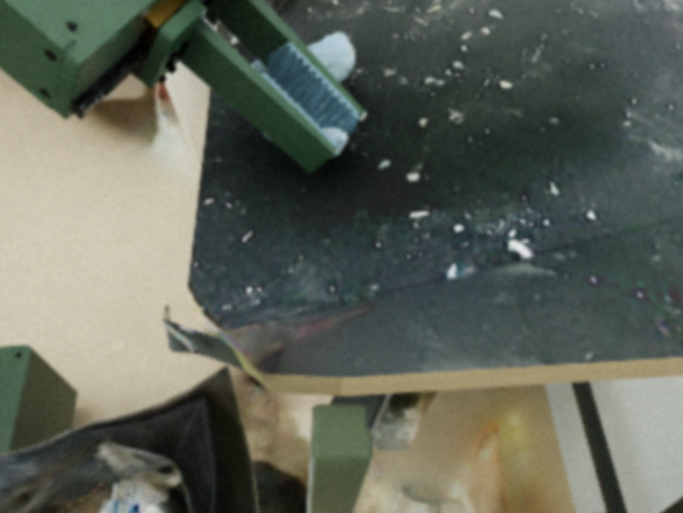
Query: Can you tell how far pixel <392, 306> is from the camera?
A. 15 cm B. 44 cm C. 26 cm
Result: C.
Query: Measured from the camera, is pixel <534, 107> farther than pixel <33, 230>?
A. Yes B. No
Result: B.
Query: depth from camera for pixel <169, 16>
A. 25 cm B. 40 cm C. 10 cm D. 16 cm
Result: A.
